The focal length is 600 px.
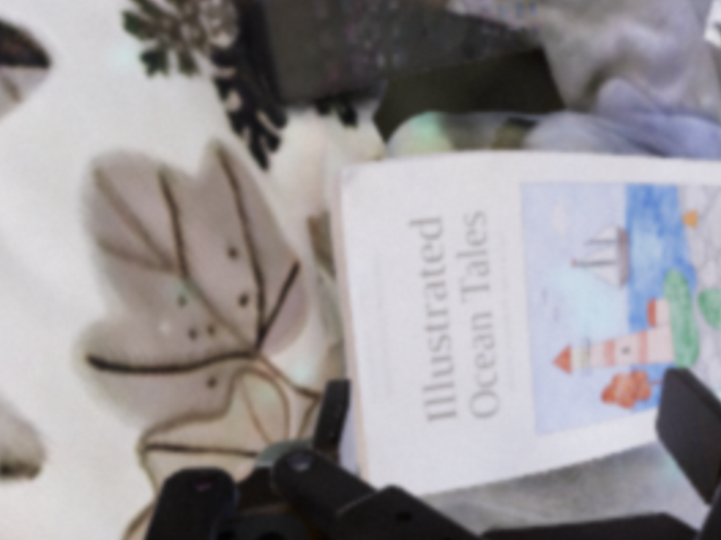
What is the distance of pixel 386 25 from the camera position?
245 millimetres

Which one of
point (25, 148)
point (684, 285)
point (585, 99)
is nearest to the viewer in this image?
point (25, 148)

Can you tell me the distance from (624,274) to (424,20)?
0.142 metres

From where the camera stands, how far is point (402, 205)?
213mm

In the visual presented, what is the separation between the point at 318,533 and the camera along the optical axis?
10.8 centimetres

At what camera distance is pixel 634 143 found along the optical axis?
294 millimetres

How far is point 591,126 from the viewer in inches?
11.73

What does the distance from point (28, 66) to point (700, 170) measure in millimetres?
255

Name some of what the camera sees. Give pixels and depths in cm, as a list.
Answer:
- dark grey remote (378, 34): 24.3 cm

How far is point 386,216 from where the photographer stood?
212 mm

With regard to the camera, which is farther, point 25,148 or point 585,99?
point 585,99

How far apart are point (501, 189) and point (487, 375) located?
7.0 cm

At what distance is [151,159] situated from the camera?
17.0 centimetres

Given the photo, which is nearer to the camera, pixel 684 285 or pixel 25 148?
pixel 25 148

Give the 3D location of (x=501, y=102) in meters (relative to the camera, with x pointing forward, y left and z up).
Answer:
(0.358, -0.086, 0.106)

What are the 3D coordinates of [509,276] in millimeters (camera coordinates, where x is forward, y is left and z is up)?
(223, -56, -2)

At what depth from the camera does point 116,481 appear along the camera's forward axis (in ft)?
0.537

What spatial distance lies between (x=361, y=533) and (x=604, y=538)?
0.130 feet
